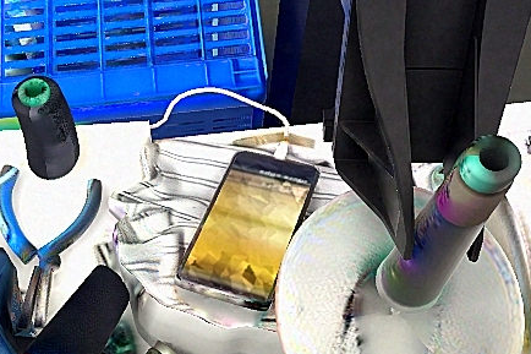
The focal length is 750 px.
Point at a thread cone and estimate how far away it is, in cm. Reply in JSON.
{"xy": [499, 167], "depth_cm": 25.1}
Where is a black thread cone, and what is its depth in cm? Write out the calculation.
Location: (34, 94)
Opposite edges: (22, 133), (73, 119)
Apparent span = √((73 - 22)² + (133 - 119)²) = 53 px
Real span ≈ 4.4 cm
Depth = focal length · real span / apparent span = 750 · 4.4 / 53 = 62.3 cm
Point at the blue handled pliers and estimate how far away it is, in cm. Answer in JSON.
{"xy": [20, 244], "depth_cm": 62.3}
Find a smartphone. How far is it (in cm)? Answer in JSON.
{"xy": [252, 214], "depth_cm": 60.2}
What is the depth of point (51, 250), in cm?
62.3
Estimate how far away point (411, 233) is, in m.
0.305
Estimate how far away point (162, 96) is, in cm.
79.8
